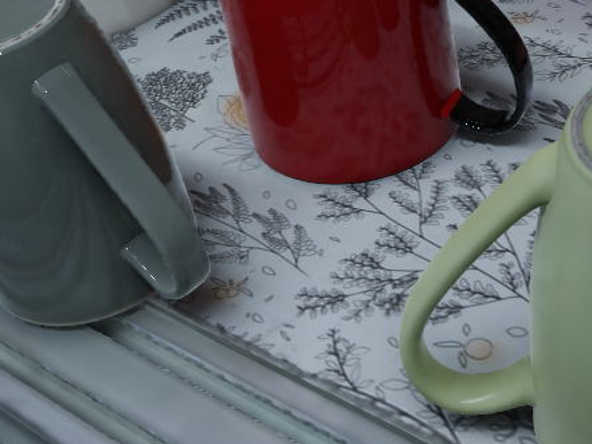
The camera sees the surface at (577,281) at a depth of 223 millimeters.
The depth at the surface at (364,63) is 361 millimeters.
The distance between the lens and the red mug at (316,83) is 367 millimeters.
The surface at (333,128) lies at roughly 377 millimeters from the camera.
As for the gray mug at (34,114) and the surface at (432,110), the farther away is the surface at (432,110).
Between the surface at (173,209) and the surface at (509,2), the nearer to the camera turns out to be the surface at (173,209).
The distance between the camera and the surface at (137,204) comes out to 318 millimeters.
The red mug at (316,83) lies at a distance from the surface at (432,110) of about 50 millimeters.
